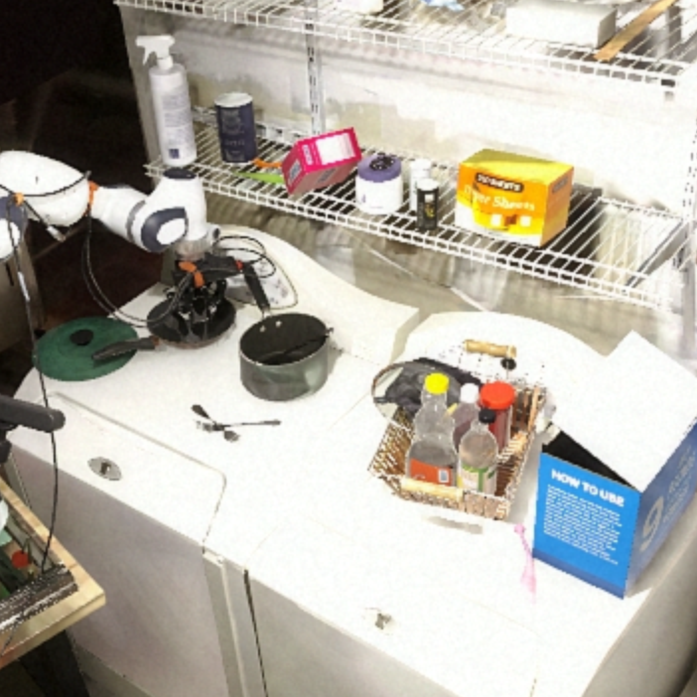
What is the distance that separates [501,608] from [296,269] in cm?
96.6

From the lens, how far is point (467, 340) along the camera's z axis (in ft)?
6.834

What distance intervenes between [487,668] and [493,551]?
0.214 m

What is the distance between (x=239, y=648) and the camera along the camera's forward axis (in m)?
2.065

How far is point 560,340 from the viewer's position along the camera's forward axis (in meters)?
2.028

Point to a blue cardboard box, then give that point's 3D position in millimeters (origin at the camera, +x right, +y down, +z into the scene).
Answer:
(610, 525), at (401, 272, 1621)

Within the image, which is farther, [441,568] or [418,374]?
[418,374]

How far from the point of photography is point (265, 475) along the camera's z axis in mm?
1978

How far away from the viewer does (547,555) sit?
1742 mm

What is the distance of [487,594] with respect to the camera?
5.607ft

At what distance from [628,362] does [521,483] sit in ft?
1.055

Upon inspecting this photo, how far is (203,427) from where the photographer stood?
2.087 metres

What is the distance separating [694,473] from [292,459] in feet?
2.367

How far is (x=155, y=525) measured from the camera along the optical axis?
201.8cm

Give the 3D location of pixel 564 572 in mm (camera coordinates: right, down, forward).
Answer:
(358, 372, 1737)

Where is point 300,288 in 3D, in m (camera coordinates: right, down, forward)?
(-0.106, -0.128, 2.334)

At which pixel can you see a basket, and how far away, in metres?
(410, 485), 1.726 metres
